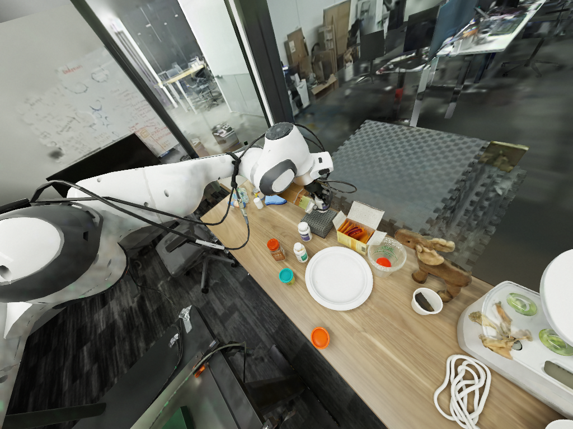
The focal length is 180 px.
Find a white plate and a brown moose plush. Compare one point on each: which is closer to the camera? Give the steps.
White plate: pixel (341, 284), depth ≈ 61.7 cm
Brown moose plush: pixel (426, 260), depth ≈ 46.3 cm
Comparison: 46.3 < 61.7
Closer to the camera: brown moose plush
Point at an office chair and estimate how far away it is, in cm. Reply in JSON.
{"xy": [173, 257], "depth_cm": 166.5}
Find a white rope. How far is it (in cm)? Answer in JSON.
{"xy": [453, 418], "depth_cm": 38.7}
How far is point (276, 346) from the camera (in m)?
1.467
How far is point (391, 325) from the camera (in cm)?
51.4
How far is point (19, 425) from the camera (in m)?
0.405
